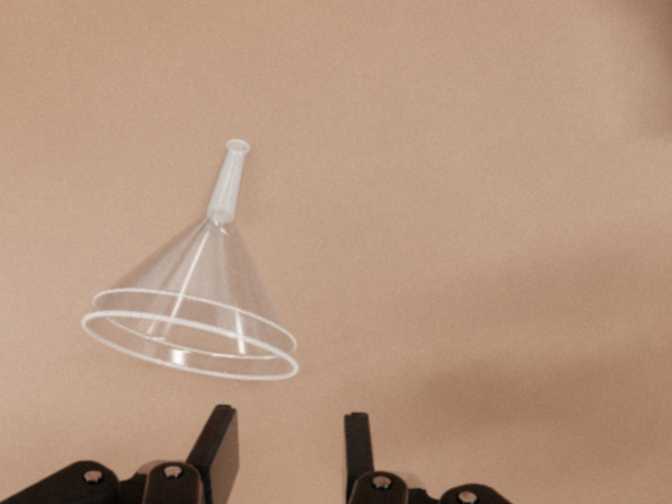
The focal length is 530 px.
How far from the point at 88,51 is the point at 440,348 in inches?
10.55

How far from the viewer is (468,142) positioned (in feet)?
0.90

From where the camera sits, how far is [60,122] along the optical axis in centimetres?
28.2

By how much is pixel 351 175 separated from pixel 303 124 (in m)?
0.04

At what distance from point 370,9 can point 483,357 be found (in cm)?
20.1

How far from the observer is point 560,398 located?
0.27 metres

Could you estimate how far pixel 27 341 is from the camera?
0.28 m

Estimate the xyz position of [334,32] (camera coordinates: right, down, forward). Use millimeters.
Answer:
(-1, -123, 279)

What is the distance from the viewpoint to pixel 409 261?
27.2 cm

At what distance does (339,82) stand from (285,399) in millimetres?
171

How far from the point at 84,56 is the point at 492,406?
1.019 ft

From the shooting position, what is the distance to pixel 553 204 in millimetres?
271

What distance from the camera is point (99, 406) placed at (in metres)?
0.27

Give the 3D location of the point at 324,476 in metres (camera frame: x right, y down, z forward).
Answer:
(-0.006, 0.120, 0.267)

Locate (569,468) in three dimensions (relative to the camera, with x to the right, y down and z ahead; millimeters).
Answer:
(133, 121, 263)

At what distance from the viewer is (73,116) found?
282mm

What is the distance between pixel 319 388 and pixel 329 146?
0.416ft

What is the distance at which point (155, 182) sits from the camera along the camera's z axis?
278 mm

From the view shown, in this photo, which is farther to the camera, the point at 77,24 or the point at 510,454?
the point at 77,24
